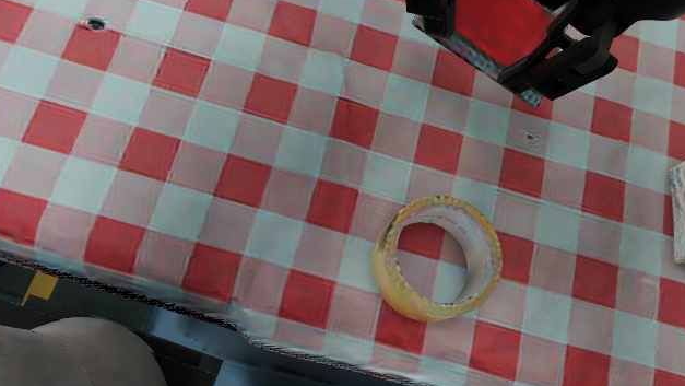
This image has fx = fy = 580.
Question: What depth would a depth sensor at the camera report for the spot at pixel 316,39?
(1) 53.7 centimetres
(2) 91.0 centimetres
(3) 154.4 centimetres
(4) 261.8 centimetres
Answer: (1)

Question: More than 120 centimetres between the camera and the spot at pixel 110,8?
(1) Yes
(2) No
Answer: (2)

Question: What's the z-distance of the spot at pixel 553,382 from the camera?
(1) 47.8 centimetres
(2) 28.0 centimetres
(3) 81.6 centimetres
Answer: (1)

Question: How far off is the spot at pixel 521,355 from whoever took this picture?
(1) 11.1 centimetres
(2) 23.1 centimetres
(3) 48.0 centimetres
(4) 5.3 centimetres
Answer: (3)

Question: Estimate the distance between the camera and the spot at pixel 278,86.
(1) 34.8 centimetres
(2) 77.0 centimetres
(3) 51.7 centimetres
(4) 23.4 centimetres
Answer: (3)

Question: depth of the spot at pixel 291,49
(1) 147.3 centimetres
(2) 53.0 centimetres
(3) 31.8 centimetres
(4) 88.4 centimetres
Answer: (2)

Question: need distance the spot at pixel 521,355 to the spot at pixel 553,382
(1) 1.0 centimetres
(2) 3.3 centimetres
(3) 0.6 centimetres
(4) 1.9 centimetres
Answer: (2)

